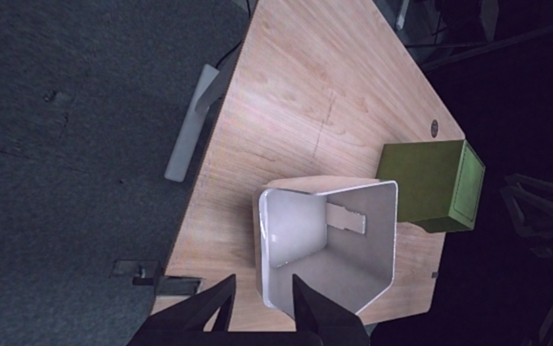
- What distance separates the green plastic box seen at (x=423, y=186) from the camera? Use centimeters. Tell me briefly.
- Depth: 32.0 centimetres.
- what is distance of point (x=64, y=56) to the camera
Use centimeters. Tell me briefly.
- Roughly 57.0 centimetres.
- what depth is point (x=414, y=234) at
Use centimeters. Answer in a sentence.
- The depth is 51.6 centimetres.
